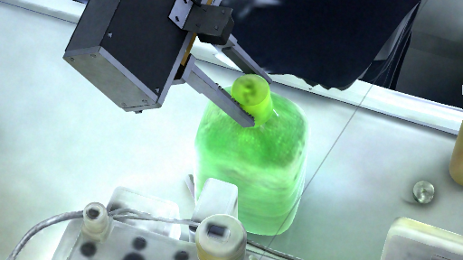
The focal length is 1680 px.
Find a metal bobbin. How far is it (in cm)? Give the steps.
Position in the image: (424, 188)
Edge pixels: (420, 203), (426, 181)
Apparent size = sqrt((426 - 420)^2 + (203 - 181)^2) = 23 px
Real size: about 2.1 cm
Distance = focal length * real size / apparent size = 1680 * 2.1 / 23 = 153.4 cm
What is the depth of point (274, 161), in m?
1.453
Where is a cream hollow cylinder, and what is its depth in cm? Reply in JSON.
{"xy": [99, 221], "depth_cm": 131.6}
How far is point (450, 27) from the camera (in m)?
2.004
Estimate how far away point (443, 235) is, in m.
1.286
